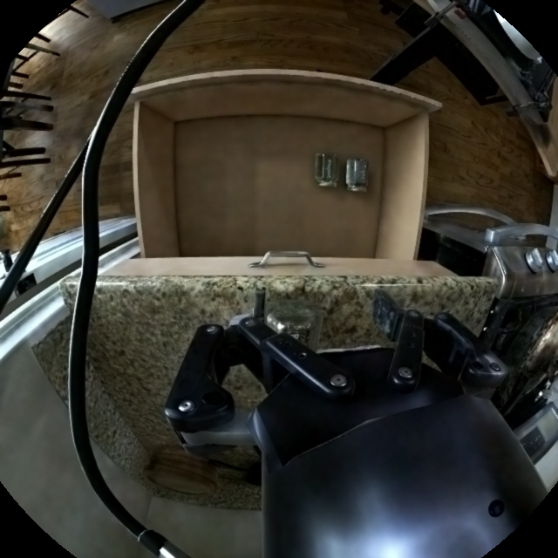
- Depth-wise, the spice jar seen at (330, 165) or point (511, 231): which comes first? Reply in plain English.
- Point (511, 231) is closest.
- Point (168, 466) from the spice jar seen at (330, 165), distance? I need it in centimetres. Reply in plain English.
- roughly 83 cm
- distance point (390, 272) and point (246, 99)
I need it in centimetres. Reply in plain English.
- I get 48 cm.
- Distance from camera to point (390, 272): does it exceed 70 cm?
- no
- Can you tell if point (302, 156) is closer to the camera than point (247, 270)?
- no
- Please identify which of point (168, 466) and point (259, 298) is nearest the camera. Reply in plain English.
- Point (259, 298) is closer to the camera.
